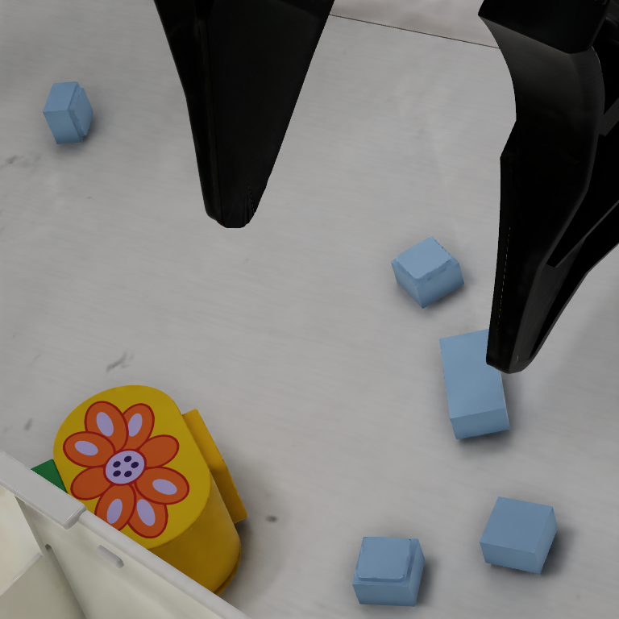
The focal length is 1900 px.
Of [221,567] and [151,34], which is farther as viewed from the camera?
[151,34]

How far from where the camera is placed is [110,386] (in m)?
0.602

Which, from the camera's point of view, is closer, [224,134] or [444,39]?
[224,134]

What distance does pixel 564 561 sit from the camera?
51.4 centimetres

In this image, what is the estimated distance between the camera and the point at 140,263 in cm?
63.9

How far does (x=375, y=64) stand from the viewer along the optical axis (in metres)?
0.682

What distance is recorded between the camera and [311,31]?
47.4 cm

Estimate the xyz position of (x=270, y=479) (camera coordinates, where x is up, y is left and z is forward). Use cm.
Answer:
(-5.0, 1.2, 55.9)

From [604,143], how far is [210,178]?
0.102m

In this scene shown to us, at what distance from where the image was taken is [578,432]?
0.544 meters

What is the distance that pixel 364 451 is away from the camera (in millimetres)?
558

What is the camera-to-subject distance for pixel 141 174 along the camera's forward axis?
2.201 feet

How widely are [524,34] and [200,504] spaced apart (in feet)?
0.696

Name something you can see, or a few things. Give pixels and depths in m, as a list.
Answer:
- small light blue toy brick [430,267]: 0.588 m

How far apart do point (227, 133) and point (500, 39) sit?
4.57 inches

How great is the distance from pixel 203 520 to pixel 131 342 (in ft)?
0.359

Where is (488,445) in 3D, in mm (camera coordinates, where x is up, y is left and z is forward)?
(-39, -52, 549)

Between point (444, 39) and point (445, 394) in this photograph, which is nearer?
point (445, 394)
